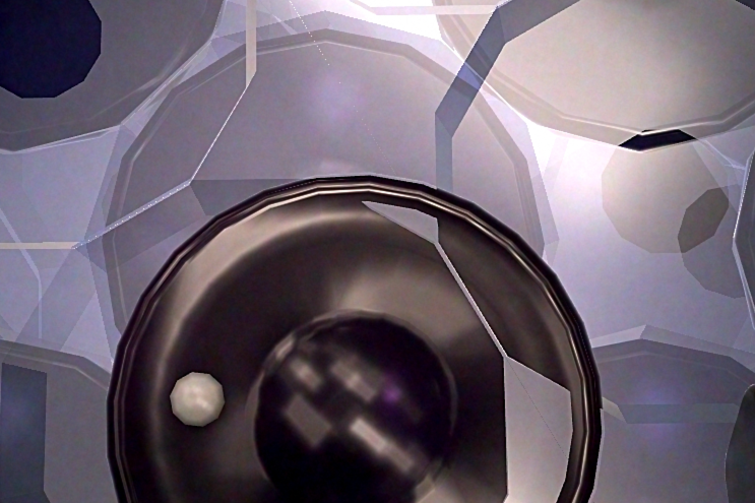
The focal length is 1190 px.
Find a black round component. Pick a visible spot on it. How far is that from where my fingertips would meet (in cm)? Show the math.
Where the fingertips would meet: pixel (339, 427), depth ≈ 9.2 cm
Black round component: pixel (333, 447), depth ≈ 10.5 cm
Ahead = object depth - fingertip depth = 10.5 - 9.2 = 1.3 cm
Right of the fingertips ≈ -0.1 cm
Down from the fingertips ≈ 0.3 cm
Distance = √(ahead² + right² + down²) = √(1.3² + (-0.1)² + 0.3²) = 1.3 cm
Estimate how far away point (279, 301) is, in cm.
11.0
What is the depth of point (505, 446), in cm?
10.8
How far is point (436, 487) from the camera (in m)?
0.11
